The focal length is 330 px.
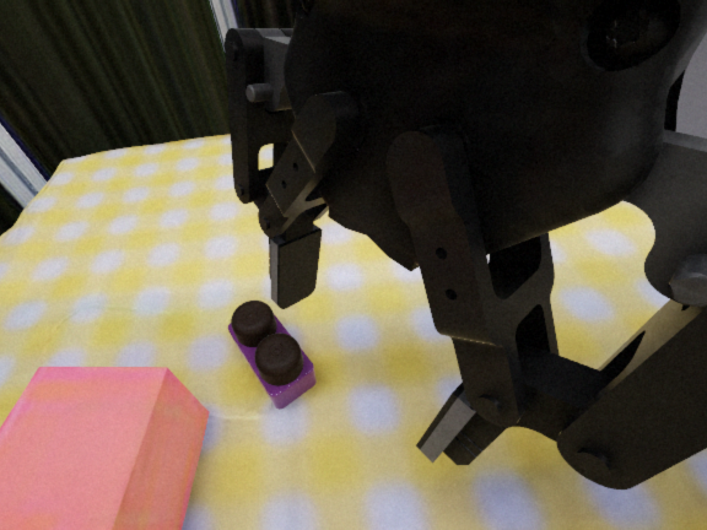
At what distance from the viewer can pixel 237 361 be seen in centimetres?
22.4

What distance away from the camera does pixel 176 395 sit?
0.159 metres

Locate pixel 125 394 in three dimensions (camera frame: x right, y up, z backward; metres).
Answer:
(-0.109, -0.062, -0.142)

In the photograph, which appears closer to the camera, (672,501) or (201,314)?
(672,501)

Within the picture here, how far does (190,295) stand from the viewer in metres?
0.262

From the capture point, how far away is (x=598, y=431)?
0.221 ft

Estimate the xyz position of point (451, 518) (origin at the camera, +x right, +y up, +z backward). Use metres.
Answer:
(0.046, -0.126, -0.173)

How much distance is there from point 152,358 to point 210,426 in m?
0.071

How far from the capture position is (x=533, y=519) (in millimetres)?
176

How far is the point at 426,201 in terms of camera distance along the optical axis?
0.210ft

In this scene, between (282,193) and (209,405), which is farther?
(209,405)

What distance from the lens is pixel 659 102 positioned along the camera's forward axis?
0.050m

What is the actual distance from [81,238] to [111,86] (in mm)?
371

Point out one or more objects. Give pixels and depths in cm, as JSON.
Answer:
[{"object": "small purple brick", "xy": [269, 368], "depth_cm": 18.2}]

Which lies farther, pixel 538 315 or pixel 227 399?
pixel 227 399

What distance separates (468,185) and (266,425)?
190 mm

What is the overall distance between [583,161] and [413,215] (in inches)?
1.04

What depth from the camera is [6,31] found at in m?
0.383
